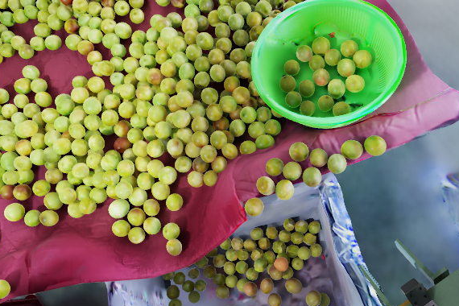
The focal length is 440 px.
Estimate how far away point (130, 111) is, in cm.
90.5
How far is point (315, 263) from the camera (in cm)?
109.8
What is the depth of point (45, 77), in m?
1.00
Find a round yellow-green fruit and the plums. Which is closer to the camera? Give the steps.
Round yellow-green fruit: at (380, 146), depth ≈ 76.2 cm
Plums: at (276, 272), depth ≈ 104.5 cm
Depths: 76.2 < 104.5
Answer: round yellow-green fruit
